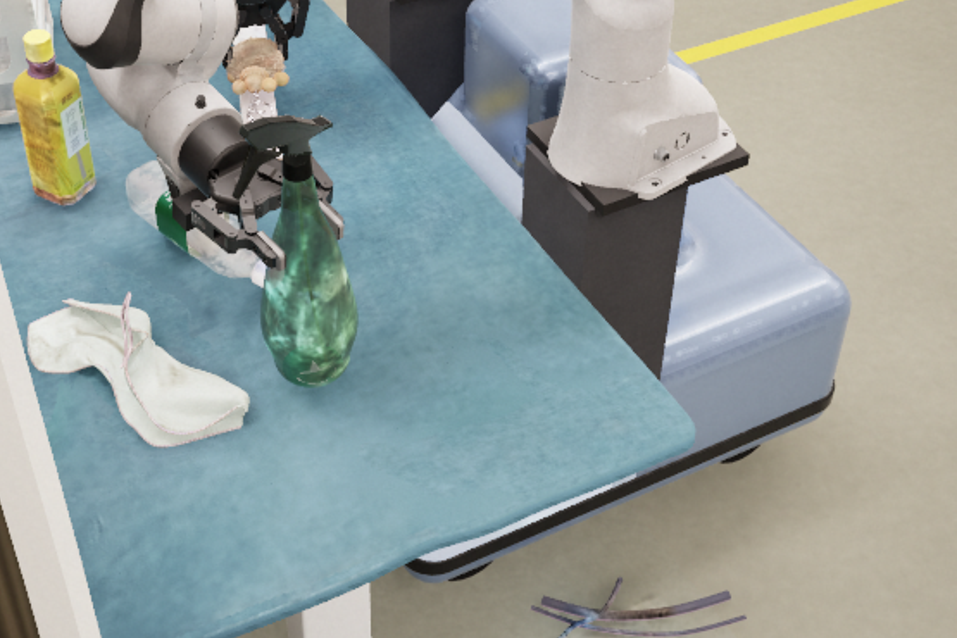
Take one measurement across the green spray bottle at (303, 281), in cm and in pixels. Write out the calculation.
Physical size ≈ 8.2 cm
Edge pixels: (263, 281), (349, 281)
Size in the image = 349 - 263 = 86 px
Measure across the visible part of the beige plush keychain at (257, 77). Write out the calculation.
Physical size ≈ 7.0 cm
Edge pixels: (232, 90), (284, 65)
Size in the image = √((284 - 232)² + (90 - 65)²) = 58 px
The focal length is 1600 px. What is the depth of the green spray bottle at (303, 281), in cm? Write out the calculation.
Depth = focal length × physical size / size in the image = 1600 × 8.2 / 86 = 152.6 cm
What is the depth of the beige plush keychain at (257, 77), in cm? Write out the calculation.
Depth = focal length × physical size / size in the image = 1600 × 7.0 / 58 = 193.1 cm
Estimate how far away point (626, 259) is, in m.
1.911
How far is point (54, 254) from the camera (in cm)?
177.0
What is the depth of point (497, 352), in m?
1.652
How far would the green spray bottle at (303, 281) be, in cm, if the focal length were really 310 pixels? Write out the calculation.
Depth = focal length × physical size / size in the image = 310 × 8.2 / 86 = 29.6 cm
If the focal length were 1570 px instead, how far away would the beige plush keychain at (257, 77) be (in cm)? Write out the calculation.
Depth = focal length × physical size / size in the image = 1570 × 7.0 / 58 = 189.5 cm
